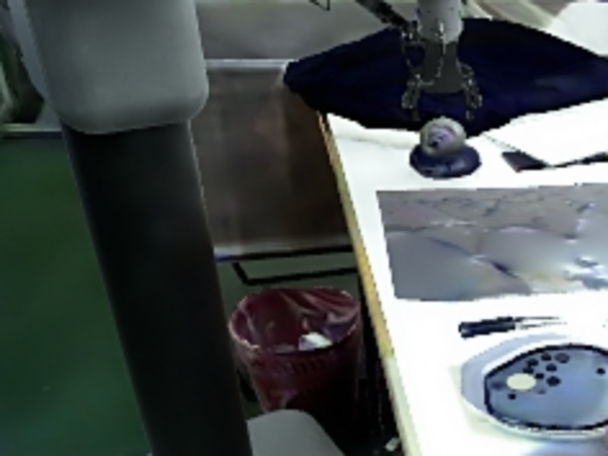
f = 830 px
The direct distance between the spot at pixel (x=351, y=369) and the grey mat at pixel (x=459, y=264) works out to 84 cm.
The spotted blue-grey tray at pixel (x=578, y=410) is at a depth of 71 cm.
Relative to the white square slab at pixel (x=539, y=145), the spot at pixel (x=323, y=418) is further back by 48 cm.
